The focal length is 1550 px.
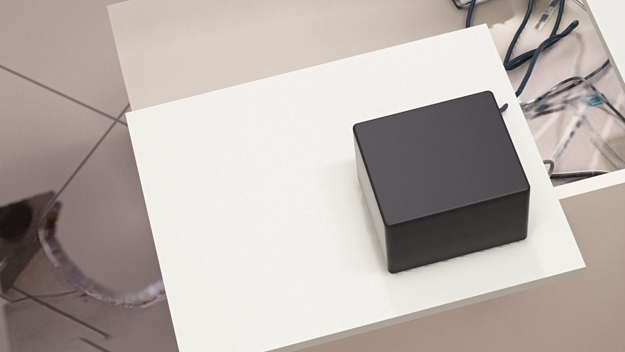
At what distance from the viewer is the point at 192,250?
1629mm

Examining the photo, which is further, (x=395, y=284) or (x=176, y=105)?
(x=176, y=105)

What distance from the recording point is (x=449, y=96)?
171.2 cm

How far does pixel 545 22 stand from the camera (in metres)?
2.05

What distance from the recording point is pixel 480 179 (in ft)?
5.03

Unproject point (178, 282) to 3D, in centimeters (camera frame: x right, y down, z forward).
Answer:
(-13.8, 11.0, 160.8)

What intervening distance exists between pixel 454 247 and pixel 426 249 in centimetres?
3.1

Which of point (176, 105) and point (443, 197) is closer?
point (443, 197)

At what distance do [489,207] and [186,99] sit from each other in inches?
15.57

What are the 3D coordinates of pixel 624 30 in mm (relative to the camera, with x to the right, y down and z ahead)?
(351, -163, 1743)

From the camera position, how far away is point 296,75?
174.6 centimetres

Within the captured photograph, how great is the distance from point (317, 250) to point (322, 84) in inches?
8.49

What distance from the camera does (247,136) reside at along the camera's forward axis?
5.592 ft

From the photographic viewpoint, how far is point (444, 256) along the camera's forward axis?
1587 millimetres

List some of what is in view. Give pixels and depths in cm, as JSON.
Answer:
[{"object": "thin dark cable", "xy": [558, 86], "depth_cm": 197.9}, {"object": "black box", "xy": [419, 170], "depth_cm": 154.6}, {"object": "thick dark cable", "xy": [535, 56], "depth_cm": 183.9}]

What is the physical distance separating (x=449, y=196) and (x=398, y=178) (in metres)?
0.05

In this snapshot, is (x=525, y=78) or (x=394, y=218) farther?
(x=525, y=78)

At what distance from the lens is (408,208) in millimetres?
1523
